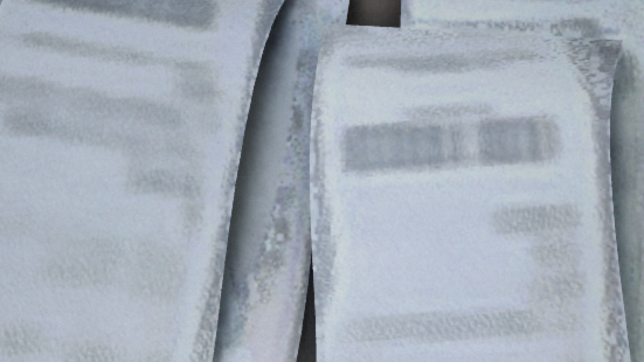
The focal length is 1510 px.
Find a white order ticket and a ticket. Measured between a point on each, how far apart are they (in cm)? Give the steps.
White order ticket: at (37, 147), depth ≈ 30.3 cm
Ticket: at (518, 263), depth ≈ 29.6 cm
Gap across the image ≈ 9.8 cm
Depth gap = 30.3 - 29.6 = 0.7 cm
Total distance = √(gap across the image² + depth gap²) = √(9.8² + 0.7²) = 9.8 cm
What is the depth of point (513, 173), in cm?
29.7
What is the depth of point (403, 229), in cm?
29.9
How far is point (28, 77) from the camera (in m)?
0.305
